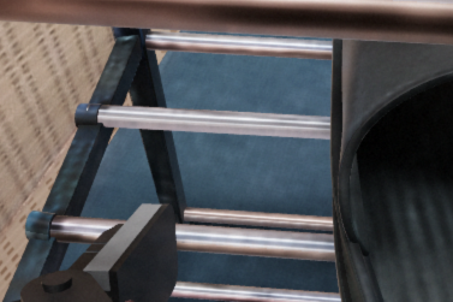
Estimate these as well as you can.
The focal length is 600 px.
Straight-line range from the fingertips to point (316, 279): 281 millimeters.
